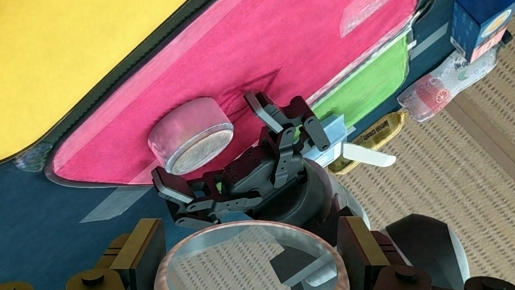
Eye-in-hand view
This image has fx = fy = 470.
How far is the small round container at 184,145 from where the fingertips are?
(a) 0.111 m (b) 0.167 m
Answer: (b)
